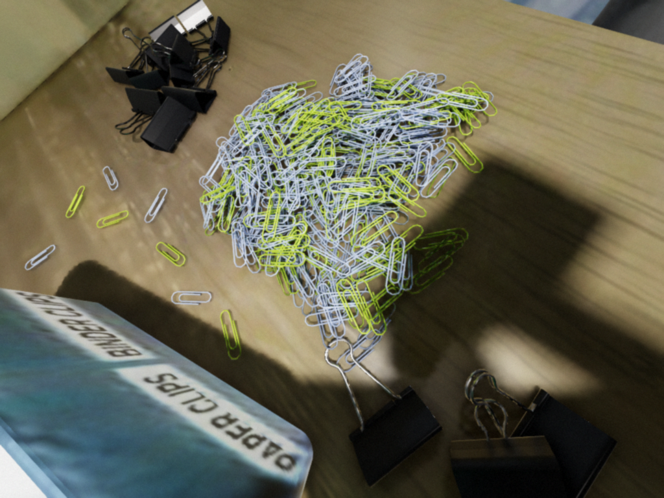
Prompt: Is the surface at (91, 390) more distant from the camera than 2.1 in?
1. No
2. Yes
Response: 2

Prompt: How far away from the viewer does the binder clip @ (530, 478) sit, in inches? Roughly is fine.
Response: 3 in

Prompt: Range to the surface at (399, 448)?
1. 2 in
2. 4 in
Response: 2

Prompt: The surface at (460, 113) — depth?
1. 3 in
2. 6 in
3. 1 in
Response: 2

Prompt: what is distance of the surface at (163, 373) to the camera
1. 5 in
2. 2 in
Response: 1

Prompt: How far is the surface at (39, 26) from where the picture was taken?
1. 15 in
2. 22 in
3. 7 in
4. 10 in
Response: 4

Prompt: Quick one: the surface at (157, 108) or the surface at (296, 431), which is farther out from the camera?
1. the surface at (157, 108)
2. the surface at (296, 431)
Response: 1

